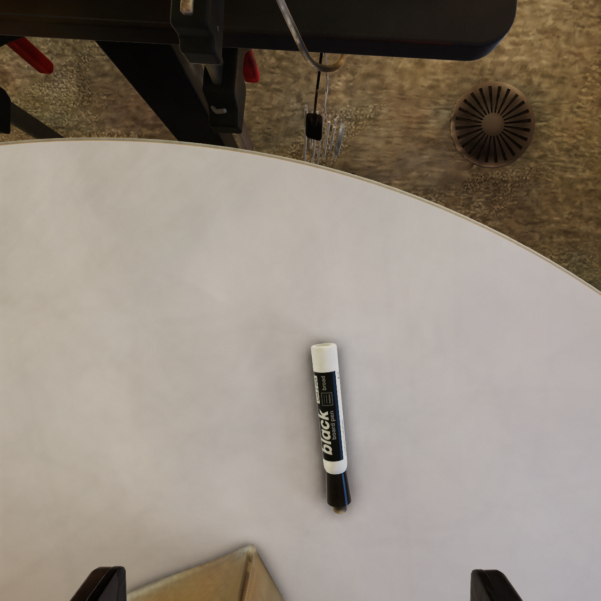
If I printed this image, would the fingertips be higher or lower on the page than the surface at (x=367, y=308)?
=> lower
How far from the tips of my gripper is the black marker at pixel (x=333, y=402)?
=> 157 millimetres
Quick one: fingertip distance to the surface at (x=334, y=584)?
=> 231 millimetres
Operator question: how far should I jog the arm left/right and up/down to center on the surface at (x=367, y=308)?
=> 50 millimetres right, then 59 millimetres up
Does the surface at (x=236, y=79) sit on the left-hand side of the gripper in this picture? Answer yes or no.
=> yes
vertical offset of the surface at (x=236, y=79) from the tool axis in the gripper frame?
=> 232 millimetres up
